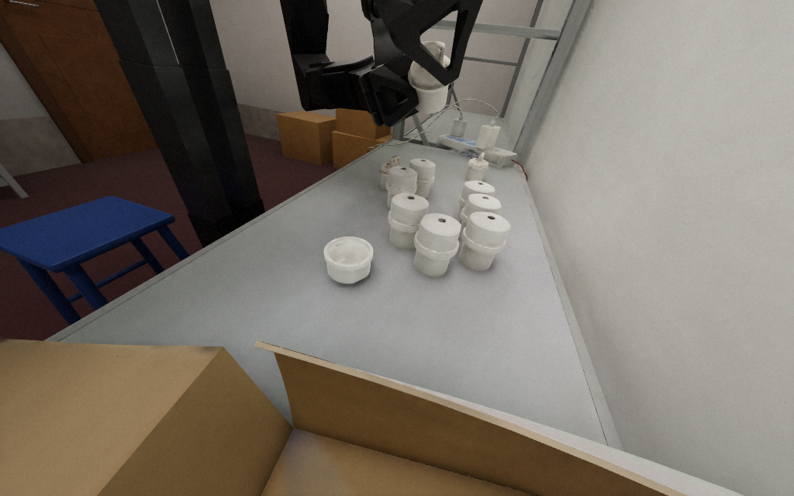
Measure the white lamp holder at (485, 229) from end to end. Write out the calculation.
Physical span ≈ 4.4 cm
Edges: (466, 225), (505, 238)
Apparent span = √((505 - 466)² + (238 - 225)²) = 41 px
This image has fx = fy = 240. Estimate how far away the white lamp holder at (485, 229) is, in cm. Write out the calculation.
Depth = focal length · physical span / apparent span = 240 · 4.4 / 41 = 25.8 cm
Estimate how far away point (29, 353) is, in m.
0.151
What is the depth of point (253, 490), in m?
0.122
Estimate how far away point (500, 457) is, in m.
0.124
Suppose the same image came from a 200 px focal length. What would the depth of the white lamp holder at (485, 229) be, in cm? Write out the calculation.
Depth = focal length · physical span / apparent span = 200 · 4.4 / 41 = 21.5 cm
